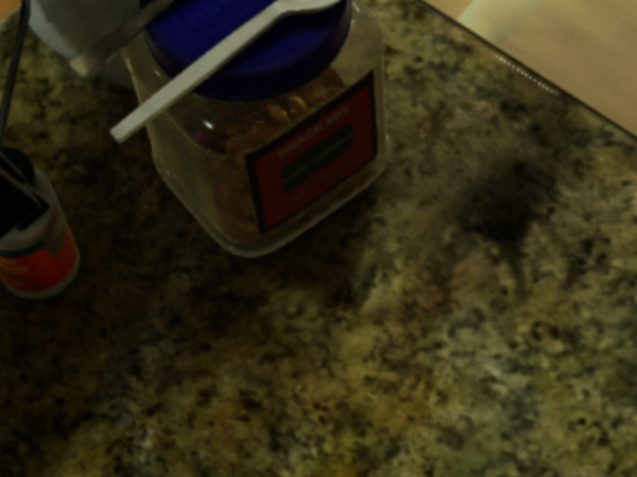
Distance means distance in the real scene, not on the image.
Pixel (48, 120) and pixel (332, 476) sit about 31 cm from each other.
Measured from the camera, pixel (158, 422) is 88 cm away.
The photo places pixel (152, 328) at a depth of 91 cm.
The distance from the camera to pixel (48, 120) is 99 cm.
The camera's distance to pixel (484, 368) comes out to 88 cm.
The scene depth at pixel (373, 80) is 86 cm.
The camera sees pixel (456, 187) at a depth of 95 cm.
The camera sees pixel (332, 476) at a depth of 86 cm.
